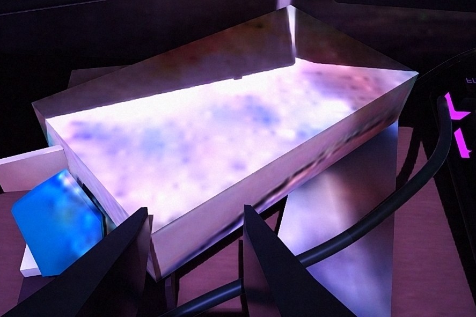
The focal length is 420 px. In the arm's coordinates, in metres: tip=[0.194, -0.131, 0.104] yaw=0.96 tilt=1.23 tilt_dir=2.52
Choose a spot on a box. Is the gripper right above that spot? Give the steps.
Box: pixel (167, 112)
Where the gripper would land: (200, 312)
Gap right in the image ≈ -0.013 m
Gap up in the image ≈ 0.050 m
Image right, in the arm's axes = (cos(yaw), sin(yaw)) = (cos(0.96), sin(0.96)) = (0.574, 0.819)
Image up, in the arm's axes = (-sin(yaw), cos(yaw)) = (-0.819, 0.574)
Move = gap right × image right + gap up × image up = -0.013 × (0.574, 0.819) + 0.050 × (-0.819, 0.574) = (-0.048, 0.018) m
Goal = tip + move = (0.194, -0.131) + (-0.048, 0.018) = (0.146, -0.113) m
Distance to move = √((-0.048)² + 0.018²) = 0.051 m
Lined up (within 0.02 m)? 0.051 ≥ 0.02, so no
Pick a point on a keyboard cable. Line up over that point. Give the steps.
Keyboard cable: pixel (392, 201)
Where the gripper would land: (200, 312)
Gap right in the image ≈ 0.069 m
Gap up in the image ≈ 0.022 m
Image right, in the arm's axes = (cos(yaw), sin(yaw)) = (cos(0.96), sin(0.96)) = (0.574, 0.819)
Image up, in the arm's axes = (-sin(yaw), cos(yaw)) = (-0.819, 0.574)
Move = gap right × image right + gap up × image up = 0.069 × (0.574, 0.819) + 0.022 × (-0.819, 0.574) = (0.022, 0.069) m
Goal = tip + move = (0.194, -0.131) + (0.022, 0.069) = (0.216, -0.062) m
Distance to move = √(0.022² + 0.069²) = 0.072 m
Lined up to begin with (within 0.02 m)? 0.072 ≥ 0.02, so no
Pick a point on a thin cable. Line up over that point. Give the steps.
Thin cable: pixel (464, 54)
Where the gripper would land: (200, 312)
Gap right in the image ≈ 0.144 m
Gap up in the image ≈ 0.134 m
Image right, in the arm's axes = (cos(yaw), sin(yaw)) = (cos(0.96), sin(0.96)) = (0.574, 0.819)
Image up, in the arm's axes = (-sin(yaw), cos(yaw)) = (-0.819, 0.574)
Move = gap right × image right + gap up × image up = 0.144 × (0.574, 0.819) + 0.134 × (-0.819, 0.574) = (-0.027, 0.195) m
Goal = tip + move = (0.194, -0.131) + (-0.027, 0.195) = (0.167, 0.064) m
Distance to move = √((-0.027)² + 0.195²) = 0.197 m
Lined up to begin with (within 0.02 m)? 0.197 ≥ 0.02, so no
